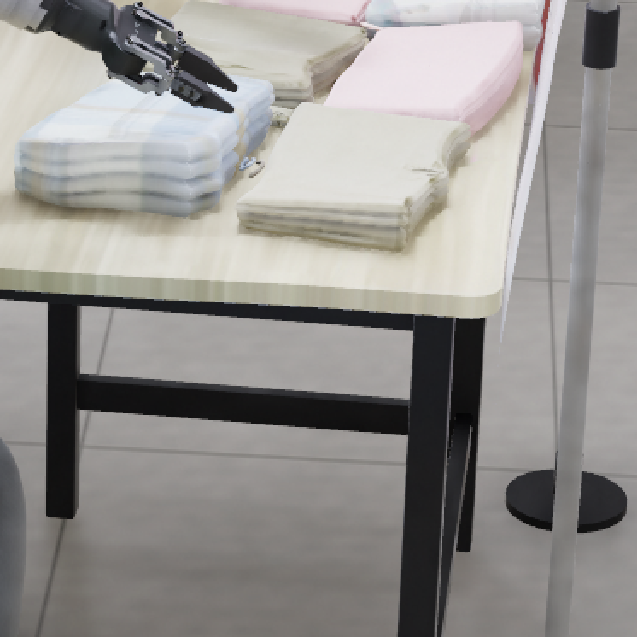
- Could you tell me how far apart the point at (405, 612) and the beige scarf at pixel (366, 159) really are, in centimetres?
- My estimate is 42cm.
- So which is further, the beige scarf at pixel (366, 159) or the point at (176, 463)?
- The more distant is the point at (176, 463).
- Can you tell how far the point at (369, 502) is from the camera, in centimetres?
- Maybe 447cm.
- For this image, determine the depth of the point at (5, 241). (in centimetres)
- Roughly 328cm.
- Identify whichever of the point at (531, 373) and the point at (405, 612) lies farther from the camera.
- The point at (531, 373) is farther.
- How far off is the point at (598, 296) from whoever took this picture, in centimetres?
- Looks like 507cm.
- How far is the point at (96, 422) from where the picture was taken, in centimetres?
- It's roughly 464cm from the lens.
